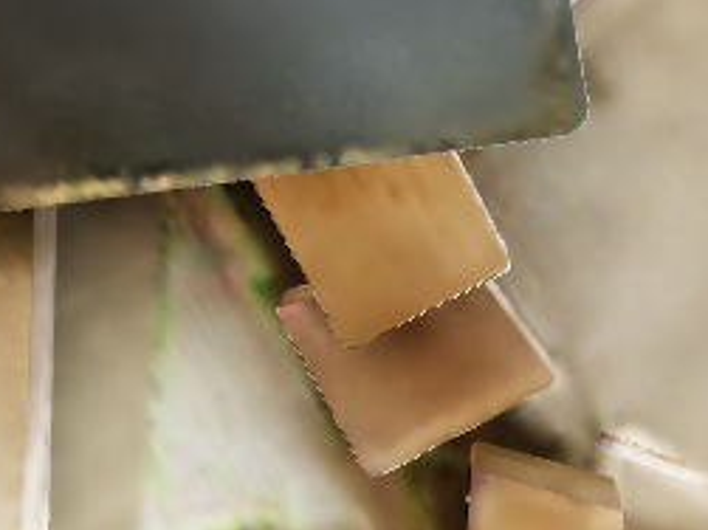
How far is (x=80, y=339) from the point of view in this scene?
177 mm

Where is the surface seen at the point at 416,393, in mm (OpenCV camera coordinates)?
(6, 12, 166)

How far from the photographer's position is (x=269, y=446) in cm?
17.8

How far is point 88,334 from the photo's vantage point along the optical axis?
176 mm

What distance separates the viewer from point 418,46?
15.5cm

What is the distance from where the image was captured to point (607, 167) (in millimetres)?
173

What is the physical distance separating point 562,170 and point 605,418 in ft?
0.08

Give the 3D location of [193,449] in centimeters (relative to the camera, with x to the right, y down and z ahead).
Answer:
(-1.6, 1.8, 17.8)

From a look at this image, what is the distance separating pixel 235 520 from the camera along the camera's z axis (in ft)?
0.59

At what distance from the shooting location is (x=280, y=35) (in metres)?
0.15

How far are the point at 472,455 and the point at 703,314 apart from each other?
27 millimetres

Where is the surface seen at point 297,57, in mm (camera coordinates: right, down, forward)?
(-5, -18, 155)

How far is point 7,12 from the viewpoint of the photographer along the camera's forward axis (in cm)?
15.6

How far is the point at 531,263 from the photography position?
0.17 m

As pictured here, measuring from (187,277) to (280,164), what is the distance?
0.92 inches

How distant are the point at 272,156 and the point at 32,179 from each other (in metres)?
0.02
